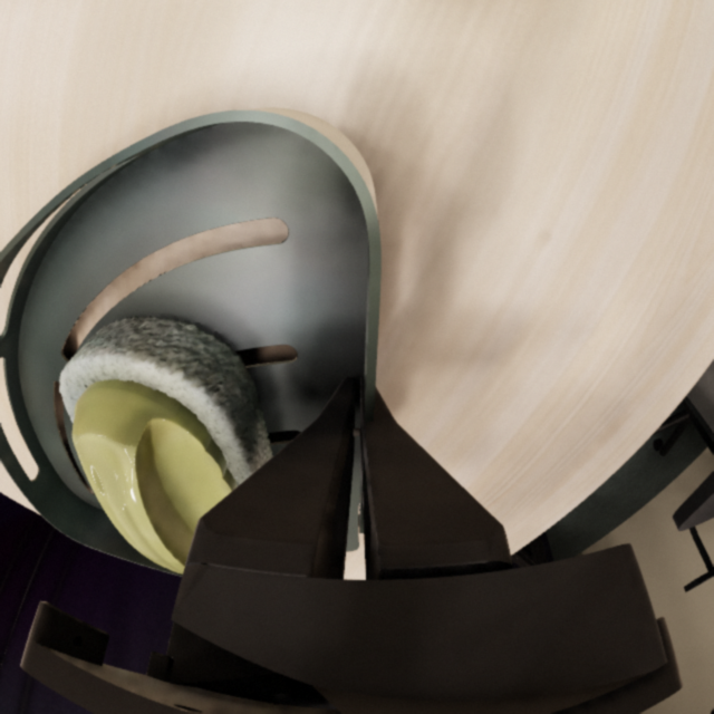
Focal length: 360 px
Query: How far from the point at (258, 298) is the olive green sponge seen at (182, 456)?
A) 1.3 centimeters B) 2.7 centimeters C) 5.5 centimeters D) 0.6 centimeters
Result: C
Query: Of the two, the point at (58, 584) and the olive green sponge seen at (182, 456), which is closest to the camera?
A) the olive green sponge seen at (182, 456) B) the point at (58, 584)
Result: A
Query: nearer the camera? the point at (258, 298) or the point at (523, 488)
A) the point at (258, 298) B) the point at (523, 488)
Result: A
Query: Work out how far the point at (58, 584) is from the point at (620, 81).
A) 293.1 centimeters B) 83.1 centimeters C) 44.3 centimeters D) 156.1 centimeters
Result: D
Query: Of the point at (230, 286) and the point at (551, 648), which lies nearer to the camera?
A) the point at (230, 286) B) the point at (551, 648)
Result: B
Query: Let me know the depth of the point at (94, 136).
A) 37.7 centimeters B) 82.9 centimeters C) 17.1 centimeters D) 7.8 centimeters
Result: D
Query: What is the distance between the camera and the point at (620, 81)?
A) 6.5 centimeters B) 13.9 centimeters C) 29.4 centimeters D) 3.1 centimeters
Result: A
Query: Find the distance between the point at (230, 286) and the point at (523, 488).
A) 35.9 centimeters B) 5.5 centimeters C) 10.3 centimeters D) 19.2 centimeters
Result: D
